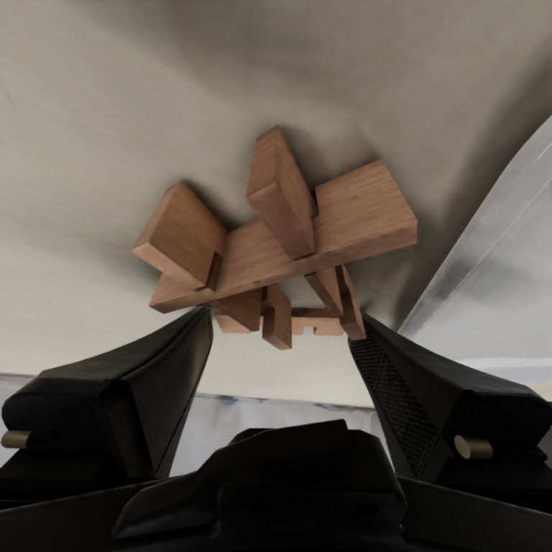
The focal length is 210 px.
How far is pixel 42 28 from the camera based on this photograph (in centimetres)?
3.8

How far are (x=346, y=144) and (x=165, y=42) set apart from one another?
0.132ft

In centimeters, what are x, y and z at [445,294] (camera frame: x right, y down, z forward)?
(6.3, 0.7, 7.9)

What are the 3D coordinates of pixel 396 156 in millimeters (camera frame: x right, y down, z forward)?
(30, -30, 53)

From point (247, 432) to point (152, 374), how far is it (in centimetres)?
4.6

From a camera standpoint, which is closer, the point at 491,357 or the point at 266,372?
the point at 491,357

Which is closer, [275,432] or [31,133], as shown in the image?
[275,432]

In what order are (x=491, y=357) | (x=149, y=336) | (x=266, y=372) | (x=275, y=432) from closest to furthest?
1. (x=275, y=432)
2. (x=149, y=336)
3. (x=491, y=357)
4. (x=266, y=372)

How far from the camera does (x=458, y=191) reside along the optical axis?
0.061 meters

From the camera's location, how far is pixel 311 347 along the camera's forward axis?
0.560ft

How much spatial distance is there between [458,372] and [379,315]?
0.059 m

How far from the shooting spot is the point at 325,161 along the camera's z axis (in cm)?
5.5

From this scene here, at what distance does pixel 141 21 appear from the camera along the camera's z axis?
0.037m

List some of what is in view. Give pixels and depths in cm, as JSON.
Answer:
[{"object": "notched wooden stick", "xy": [293, 213], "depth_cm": 3.8}]

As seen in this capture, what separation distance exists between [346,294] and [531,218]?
2.28 inches

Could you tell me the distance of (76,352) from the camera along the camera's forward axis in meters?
0.195

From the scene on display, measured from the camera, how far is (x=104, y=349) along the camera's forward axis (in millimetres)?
187

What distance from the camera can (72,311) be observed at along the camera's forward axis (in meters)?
0.127
